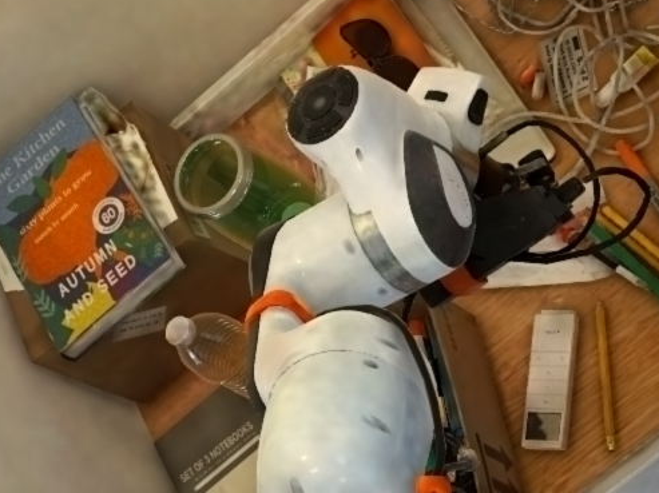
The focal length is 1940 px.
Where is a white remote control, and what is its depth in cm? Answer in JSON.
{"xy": [548, 374], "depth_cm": 184.0}
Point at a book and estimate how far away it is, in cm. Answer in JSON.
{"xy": [110, 233], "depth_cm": 196.1}
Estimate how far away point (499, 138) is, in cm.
160.9
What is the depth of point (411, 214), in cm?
144.8
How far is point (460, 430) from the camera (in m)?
1.81
